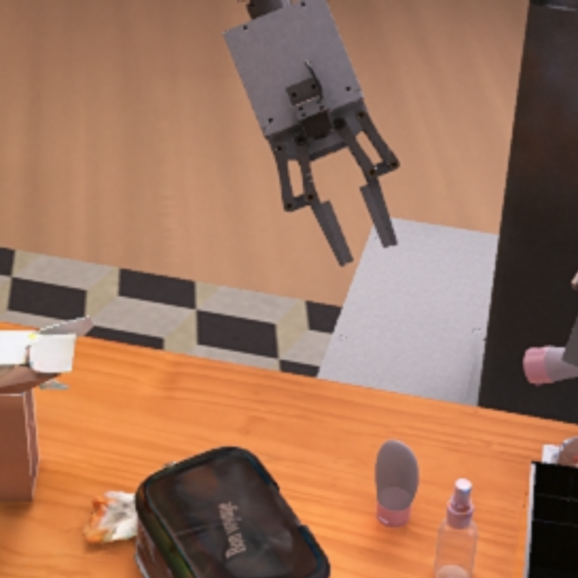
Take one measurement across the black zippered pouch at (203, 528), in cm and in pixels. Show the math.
Actual span ≈ 14.5 cm
Endpoints: (137, 528), (309, 528)
Apparent span = 309 - 137 = 172 px
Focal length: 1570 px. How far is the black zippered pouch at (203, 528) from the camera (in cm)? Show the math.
Distance = focal length * actual span / apparent span = 1570 * 14.5 / 172 = 132.4 cm
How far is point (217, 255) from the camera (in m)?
2.991
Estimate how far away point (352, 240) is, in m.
3.049
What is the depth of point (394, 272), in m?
2.241
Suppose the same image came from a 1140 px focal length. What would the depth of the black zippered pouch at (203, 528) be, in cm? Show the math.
Distance = focal length * actual span / apparent span = 1140 * 14.5 / 172 = 96.1 cm
